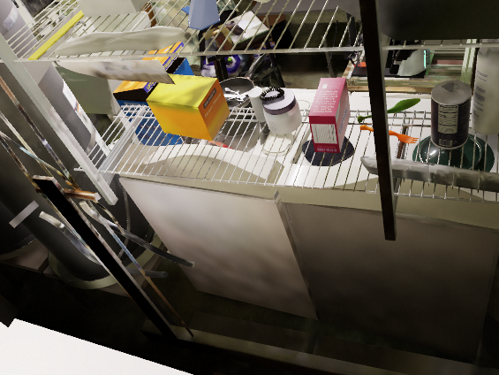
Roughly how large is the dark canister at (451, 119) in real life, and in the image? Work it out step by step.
Physical span ≈ 15.8 cm
Edges: (451, 80), (451, 149)
Apparent span = 149 − 80 = 69 px
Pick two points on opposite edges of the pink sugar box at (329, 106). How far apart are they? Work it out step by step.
Physical span ≈ 19.0 cm
Edges: (329, 78), (329, 152)
Apparent span = 152 − 78 = 74 px
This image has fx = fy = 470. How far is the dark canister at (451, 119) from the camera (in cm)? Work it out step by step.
Distance = focal length × physical span / apparent span = 470 × 15.8 / 69 = 107.6 cm
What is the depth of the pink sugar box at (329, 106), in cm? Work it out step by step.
Distance = focal length × physical span / apparent span = 470 × 19.0 / 74 = 120.7 cm
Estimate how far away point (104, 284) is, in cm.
212.5
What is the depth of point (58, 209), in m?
1.567
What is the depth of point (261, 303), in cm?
231.9
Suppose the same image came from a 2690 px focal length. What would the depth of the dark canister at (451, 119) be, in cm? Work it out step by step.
Distance = focal length × physical span / apparent span = 2690 × 15.8 / 69 = 616.0 cm
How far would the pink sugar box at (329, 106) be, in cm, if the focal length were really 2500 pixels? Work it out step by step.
Distance = focal length × physical span / apparent span = 2500 × 19.0 / 74 = 641.9 cm
